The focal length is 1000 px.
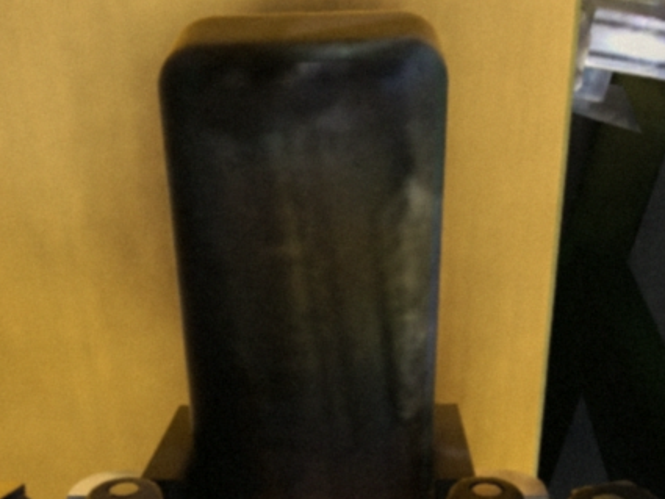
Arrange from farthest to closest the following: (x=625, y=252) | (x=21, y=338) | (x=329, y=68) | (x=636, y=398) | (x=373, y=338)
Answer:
(x=625, y=252) > (x=636, y=398) > (x=21, y=338) > (x=373, y=338) > (x=329, y=68)

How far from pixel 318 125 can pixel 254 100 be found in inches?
0.40

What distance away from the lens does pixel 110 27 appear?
18.1 centimetres

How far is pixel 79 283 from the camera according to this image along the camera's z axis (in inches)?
8.17

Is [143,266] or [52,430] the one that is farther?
[52,430]

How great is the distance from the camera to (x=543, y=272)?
20.4cm

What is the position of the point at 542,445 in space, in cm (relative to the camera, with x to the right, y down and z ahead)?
(23.6, 22.0, 112.5)

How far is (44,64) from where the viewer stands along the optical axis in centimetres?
18.4

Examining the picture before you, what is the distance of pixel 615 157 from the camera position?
3.113 ft

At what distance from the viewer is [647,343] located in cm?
84.6

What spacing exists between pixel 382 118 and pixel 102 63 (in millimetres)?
64

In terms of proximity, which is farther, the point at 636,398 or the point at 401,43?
the point at 636,398

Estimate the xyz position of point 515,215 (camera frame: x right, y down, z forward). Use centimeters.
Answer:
(3.6, -0.7, 19.8)

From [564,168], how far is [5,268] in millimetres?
114

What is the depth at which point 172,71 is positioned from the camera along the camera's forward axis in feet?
0.481

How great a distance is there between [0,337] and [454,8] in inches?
4.59

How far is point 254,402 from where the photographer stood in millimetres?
173
